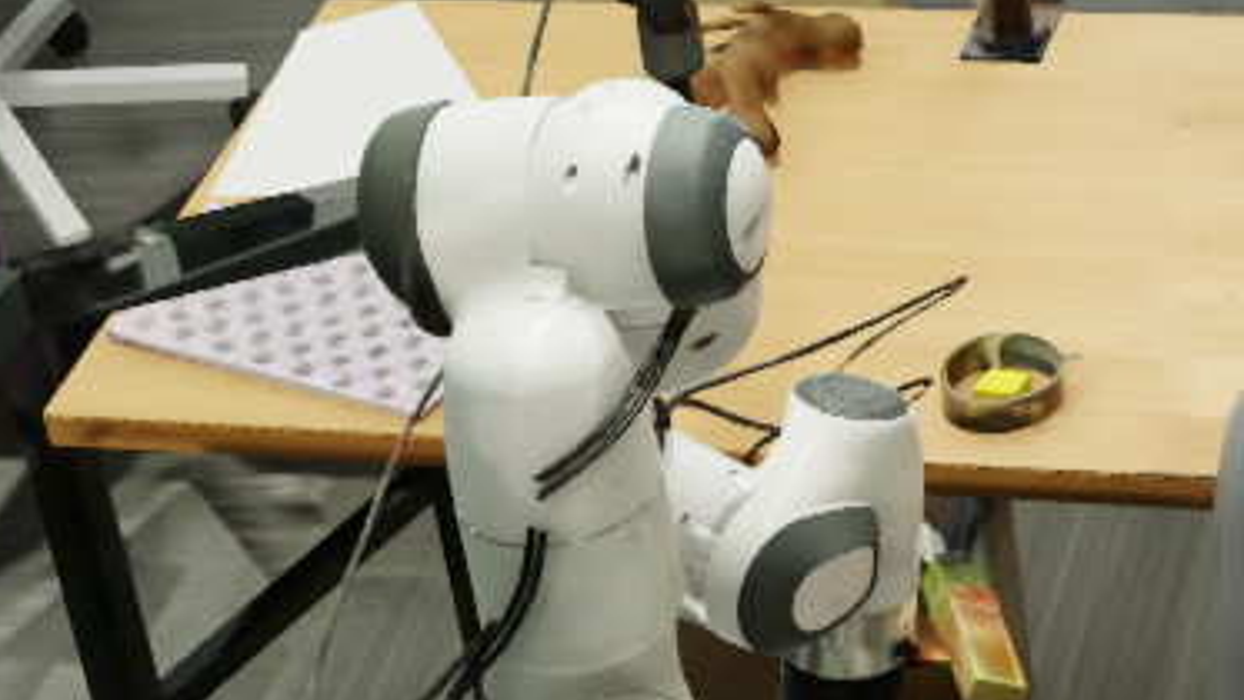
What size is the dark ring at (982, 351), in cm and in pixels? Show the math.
Real span ~ 8.2 cm
Edge pixels: (941, 383), (1063, 383)
Span in pixels = 1063 - 941 = 122 px
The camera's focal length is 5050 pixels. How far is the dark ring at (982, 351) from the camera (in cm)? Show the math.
Distance from the camera = focal length * real span / span in pixels = 5050 * 8.2 / 122 = 339.4 cm
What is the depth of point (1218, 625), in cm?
317.8
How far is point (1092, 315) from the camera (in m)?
3.505
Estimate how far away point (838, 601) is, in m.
2.941
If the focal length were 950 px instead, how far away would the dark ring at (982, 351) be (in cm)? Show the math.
Distance from the camera = focal length * real span / span in pixels = 950 * 8.2 / 122 = 63.9 cm
